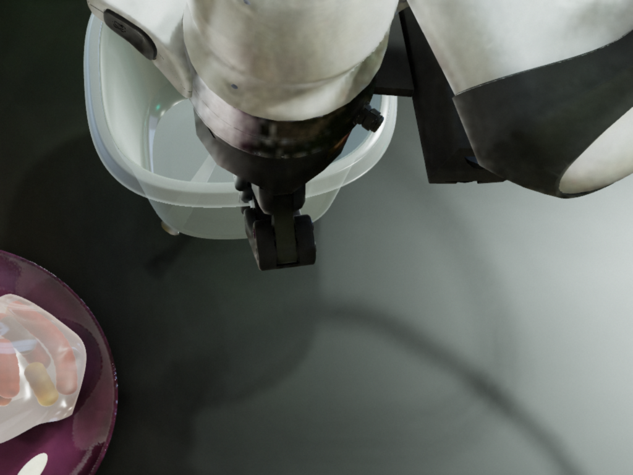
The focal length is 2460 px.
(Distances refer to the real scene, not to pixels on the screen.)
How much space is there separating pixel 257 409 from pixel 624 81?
41.8 centimetres

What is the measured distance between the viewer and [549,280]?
1345mm

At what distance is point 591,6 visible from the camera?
3.122 feet

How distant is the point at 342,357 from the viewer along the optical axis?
4.326ft

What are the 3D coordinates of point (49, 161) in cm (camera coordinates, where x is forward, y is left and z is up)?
(138.0, 15.0, 4.3)

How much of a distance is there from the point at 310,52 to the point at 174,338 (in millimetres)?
382

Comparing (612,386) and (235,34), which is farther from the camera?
(612,386)

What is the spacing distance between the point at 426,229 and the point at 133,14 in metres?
0.336

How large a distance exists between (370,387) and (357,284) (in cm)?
6.3

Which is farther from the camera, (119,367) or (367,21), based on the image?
(119,367)

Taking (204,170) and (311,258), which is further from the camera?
(204,170)

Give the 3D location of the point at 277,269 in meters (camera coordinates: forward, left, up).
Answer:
(1.346, 0.021, -0.018)

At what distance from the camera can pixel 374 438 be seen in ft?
4.246

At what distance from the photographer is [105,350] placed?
4.236 ft

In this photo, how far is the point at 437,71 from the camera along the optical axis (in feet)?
3.599

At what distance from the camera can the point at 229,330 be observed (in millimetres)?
1326

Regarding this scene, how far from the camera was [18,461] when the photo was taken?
128.0 cm
